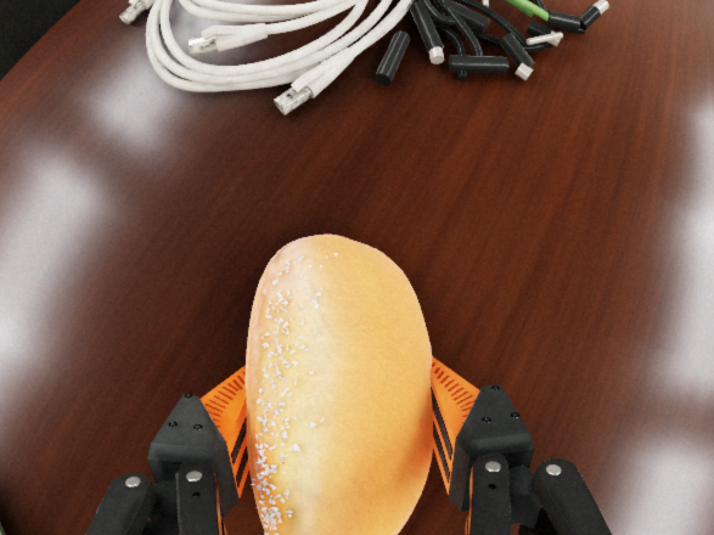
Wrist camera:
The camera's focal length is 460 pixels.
Please tell me the depth of the orange bread roll @ [336, 457] as seen from the camera. Depth: 13.5 centimetres.
Is the spot at [94, 485] less than 8.4 centimetres out from the lens? True or false? false
Which object, the spot at [229, 32] or the spot at [393, 373], has more distance to the camera? The spot at [229, 32] is farther.
Give an estimate of the distance between the orange bread roll @ [336, 457] and the spot at [280, 112]. Around 20.0 centimetres, point to point.
Determine whether the spot at [252, 225] is positioned at a distance of less than 12 centimetres from the camera. True or false? false
Estimate the camera's range to the spot at [517, 473]. It's roughly 12.8 centimetres from the lens.
Based on this photo, what's the distance between the spot at [252, 225] and the spot at [229, 32]? My estimate is 11.8 centimetres.
